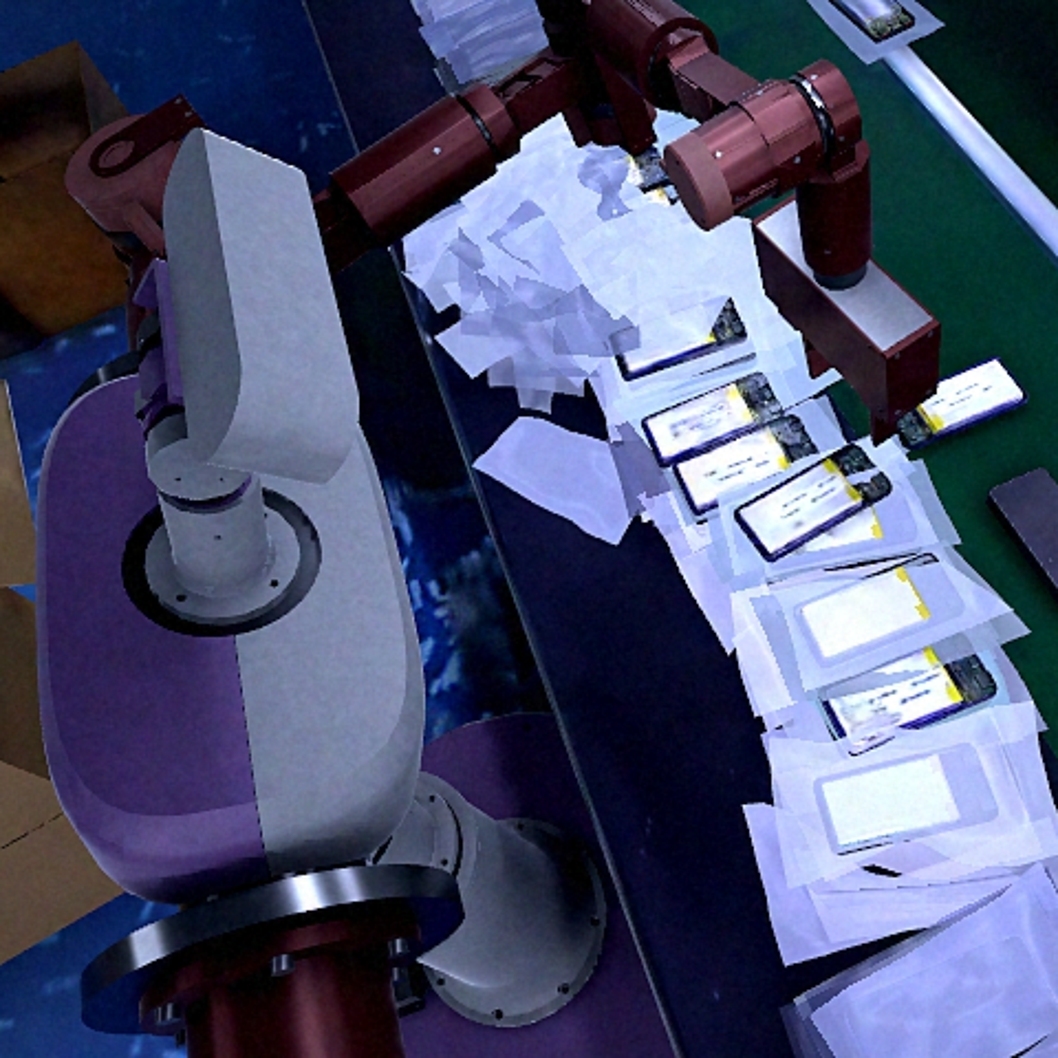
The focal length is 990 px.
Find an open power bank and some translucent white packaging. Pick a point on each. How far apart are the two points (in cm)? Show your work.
Open power bank: at (763, 519), depth ≈ 91.8 cm
Translucent white packaging: at (818, 618), depth ≈ 87.6 cm
Offset across the image ≈ 9.8 cm
Depth offset = 91.8 - 87.6 = 4.2 cm
Straight-line distance = √(offset across the image² + depth offset²) = √(9.8² + 4.2²) = 10.7 cm
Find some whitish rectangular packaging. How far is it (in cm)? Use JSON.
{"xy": [1039, 981], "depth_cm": 66.5}
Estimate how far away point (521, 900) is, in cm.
105.2
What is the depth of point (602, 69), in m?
0.819
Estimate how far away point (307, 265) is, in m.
0.363
